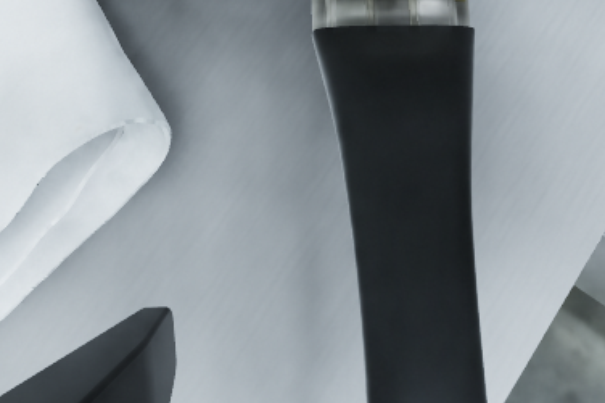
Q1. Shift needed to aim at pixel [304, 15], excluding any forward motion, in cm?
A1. Left: 1.6cm, up: 3.3cm

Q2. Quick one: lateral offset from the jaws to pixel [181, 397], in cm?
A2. Left: 5.3cm

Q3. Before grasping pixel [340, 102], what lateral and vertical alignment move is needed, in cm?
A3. Left: 0.6cm, up: 2.1cm

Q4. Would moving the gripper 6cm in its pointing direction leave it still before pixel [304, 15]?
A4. Yes

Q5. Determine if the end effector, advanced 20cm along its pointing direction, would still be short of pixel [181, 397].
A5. No

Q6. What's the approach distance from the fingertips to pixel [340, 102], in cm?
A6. About 6.4cm

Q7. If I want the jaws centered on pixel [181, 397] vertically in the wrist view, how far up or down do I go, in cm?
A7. Down: 7.6cm

